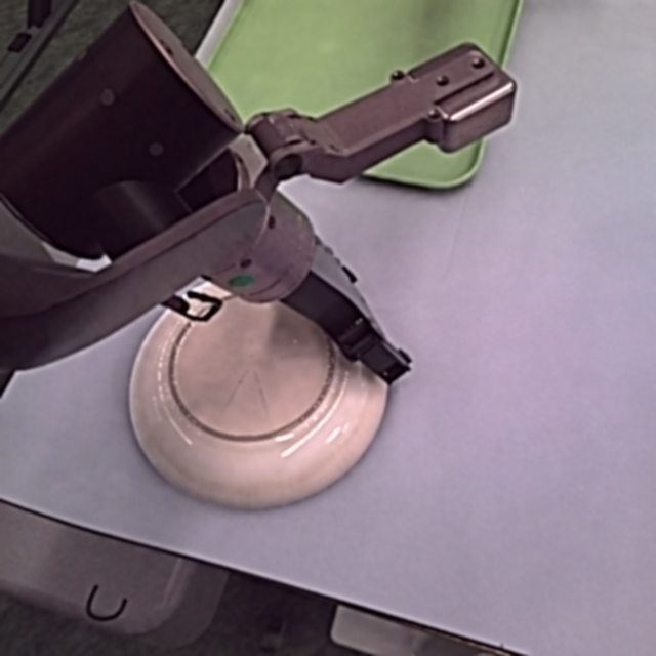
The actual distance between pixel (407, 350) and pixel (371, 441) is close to 7.3 cm.
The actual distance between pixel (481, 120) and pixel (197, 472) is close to 26.6 cm.
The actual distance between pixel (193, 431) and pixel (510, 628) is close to 22.4 cm.
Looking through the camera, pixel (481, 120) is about 32.4 cm away.
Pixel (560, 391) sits 46.4 cm from the camera.
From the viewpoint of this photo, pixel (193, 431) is 43.2 cm away.
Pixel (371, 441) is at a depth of 45.4 cm.
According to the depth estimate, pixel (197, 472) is 42.7 cm from the camera.
